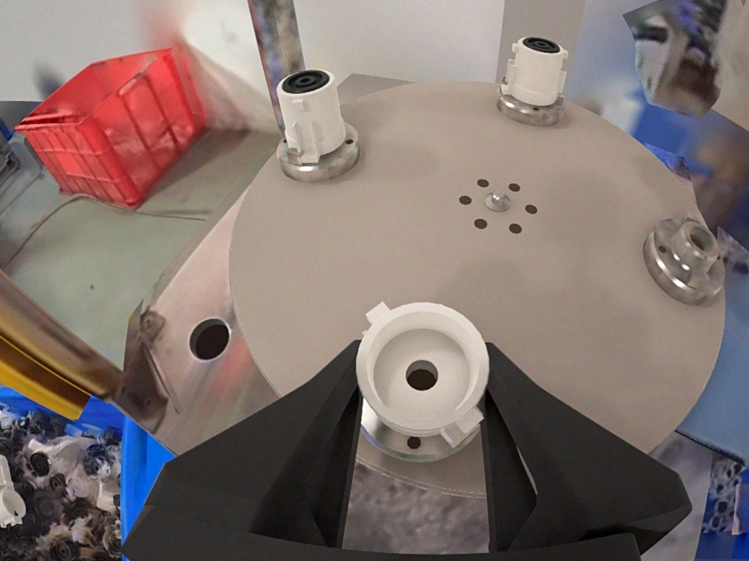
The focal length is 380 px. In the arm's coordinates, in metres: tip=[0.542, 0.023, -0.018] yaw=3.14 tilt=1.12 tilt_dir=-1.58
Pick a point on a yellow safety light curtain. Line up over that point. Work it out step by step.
Yellow safety light curtain: pixel (13, 352)
Spot straight below the gripper: (421, 379)
Offset right in the picture ≈ -0.270 m
Offset up in the picture ≈ -0.014 m (measured in the arm's xy plane; from this camera angle, the point appears above the landing spot)
Picture right, in the arm's axes = (cos(yaw), sin(yaw)) = (cos(3.14), sin(3.14)) = (-1.000, 0.002)
Picture up, in the arm's axes = (-sin(yaw), cos(yaw)) = (-0.002, -1.000)
Move = offset right * picture right + offset up * picture up = -0.270 * (-1.000, 0.002) + (-0.014) * (-0.002, -1.000) = (0.270, 0.013) m
New position = tip + move = (0.542, 0.023) + (0.270, 0.013) = (0.812, 0.036) m
Distance to move = sqrt(0.270^2 + 0.013^2) = 0.270 m
Lined up to begin with (within 0.02 m)? 0.270 >= 0.02, so no
